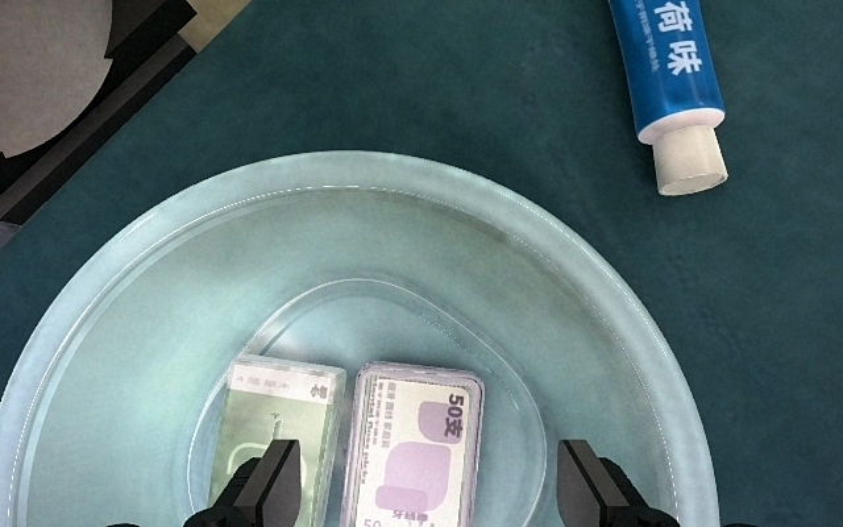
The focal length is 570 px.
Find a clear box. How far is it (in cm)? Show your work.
Location: (412, 434)
Endpoints: (347, 442), (479, 454)
Span in pixels = sqrt((479 - 347)**2 + (454 - 442)**2) = 133 px
Physical span ~ 5.8 cm
Distance = focal length * physical span / span in pixels = 570 * 5.8 / 133 = 24.9 cm
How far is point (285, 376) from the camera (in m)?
0.259
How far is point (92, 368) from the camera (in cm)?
22.3
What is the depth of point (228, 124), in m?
0.302
